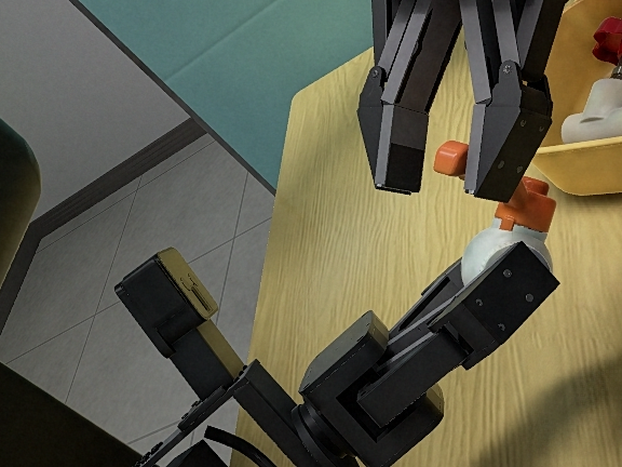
How far off is the white plastic stop valve at (616, 95) from whoever took this picture? (in cm) I'd estimate 64.6 centimetres.
The point at (381, 439) or the point at (23, 379): which one is nearer the camera? The point at (381, 439) is in front.
is the point at (375, 247) behind the point at (540, 440) depth-wise Yes
